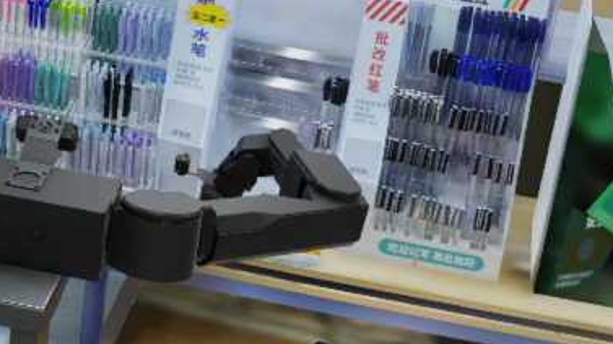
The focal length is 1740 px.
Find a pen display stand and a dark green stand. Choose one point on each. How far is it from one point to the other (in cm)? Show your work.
Pen display stand: at (428, 109), depth ≈ 308.6 cm
Dark green stand: at (591, 198), depth ≈ 301.6 cm
Offset in the image plane ≈ 31.6 cm
Depth offset = 308.6 - 301.6 = 7.0 cm
Straight-line distance = √(offset in the image plane² + depth offset²) = √(31.6² + 7.0²) = 32.4 cm
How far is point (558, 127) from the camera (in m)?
3.155
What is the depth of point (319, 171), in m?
2.797
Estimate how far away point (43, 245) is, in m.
2.511
